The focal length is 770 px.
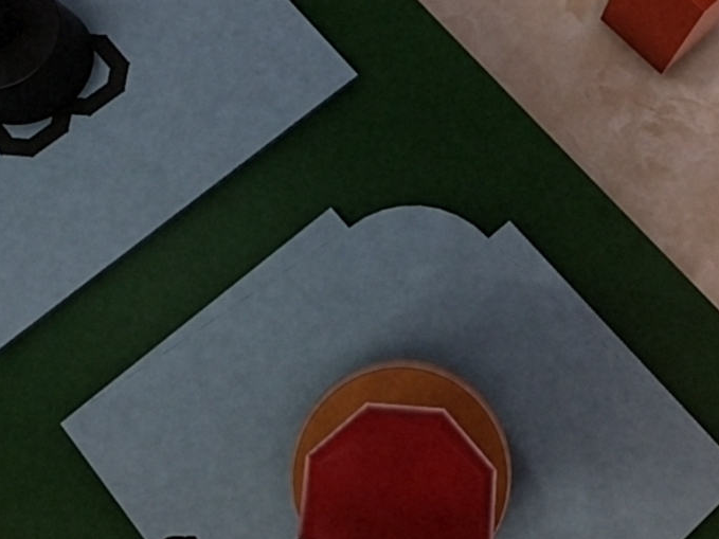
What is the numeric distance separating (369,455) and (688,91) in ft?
1.07

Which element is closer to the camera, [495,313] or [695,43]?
[495,313]

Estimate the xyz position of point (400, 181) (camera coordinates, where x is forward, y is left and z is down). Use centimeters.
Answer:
(24.7, -1.3, -2.8)

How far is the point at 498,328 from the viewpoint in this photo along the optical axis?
0.23 m

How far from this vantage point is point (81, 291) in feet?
0.80

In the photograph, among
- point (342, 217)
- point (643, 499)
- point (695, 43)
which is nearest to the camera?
point (643, 499)

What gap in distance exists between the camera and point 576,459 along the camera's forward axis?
221 millimetres

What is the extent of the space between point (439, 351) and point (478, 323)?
0.047 feet

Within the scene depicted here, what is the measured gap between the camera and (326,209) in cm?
24.6

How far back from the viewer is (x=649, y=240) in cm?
23.8

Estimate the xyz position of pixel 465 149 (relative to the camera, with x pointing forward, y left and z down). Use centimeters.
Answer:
(24.8, -3.5, -3.9)

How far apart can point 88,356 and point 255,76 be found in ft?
0.34

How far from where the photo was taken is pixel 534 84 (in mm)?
352

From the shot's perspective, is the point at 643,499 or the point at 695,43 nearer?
the point at 643,499

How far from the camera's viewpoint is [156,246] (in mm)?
246

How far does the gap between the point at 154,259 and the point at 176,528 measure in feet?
0.26

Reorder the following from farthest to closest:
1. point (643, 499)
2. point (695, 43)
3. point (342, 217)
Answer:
1. point (695, 43)
2. point (342, 217)
3. point (643, 499)

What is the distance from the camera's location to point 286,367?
0.23 m

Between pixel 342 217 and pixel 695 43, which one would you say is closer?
pixel 342 217

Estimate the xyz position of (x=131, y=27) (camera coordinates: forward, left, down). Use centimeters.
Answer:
(26.1, 7.6, -8.2)

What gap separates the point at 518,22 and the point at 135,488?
0.27 m

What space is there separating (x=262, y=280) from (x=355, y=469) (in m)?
0.16

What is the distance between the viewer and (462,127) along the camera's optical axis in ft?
0.82
